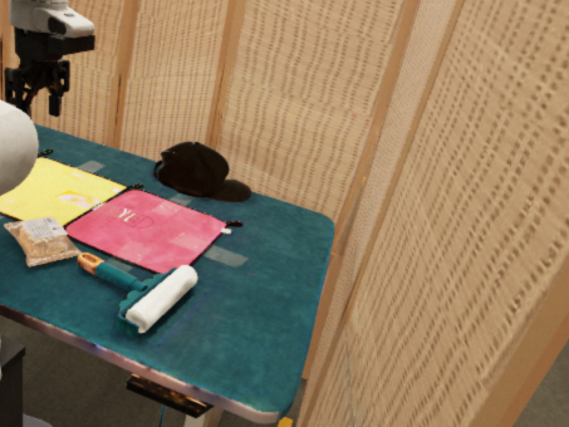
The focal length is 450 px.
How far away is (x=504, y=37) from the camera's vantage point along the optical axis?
1.980ft

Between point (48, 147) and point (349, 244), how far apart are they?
3.151 ft

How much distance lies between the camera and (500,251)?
21.19 inches

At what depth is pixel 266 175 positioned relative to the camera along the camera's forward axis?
57.14 inches

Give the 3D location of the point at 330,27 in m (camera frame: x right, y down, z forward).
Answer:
(0.128, -0.527, 1.238)

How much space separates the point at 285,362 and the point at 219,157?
658mm

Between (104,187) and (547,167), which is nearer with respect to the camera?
(547,167)

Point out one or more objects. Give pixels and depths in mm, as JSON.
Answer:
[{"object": "clear bagged package", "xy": [45, 237], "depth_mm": 817}, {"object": "pink towel", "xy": [143, 245], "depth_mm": 940}, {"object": "black cap", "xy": [186, 166], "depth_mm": 1179}]

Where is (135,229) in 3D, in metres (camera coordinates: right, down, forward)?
(-0.340, 0.034, 0.985)

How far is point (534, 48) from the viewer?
0.538 meters

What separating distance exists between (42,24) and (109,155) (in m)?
0.681

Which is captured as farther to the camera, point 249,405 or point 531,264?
point 249,405

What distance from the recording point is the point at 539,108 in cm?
51.2

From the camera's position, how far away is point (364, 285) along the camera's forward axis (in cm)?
95.9

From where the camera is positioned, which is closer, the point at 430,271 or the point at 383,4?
the point at 430,271

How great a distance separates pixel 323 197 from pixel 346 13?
554 mm

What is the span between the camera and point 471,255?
59.4cm

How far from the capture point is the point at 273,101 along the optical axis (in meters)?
1.343
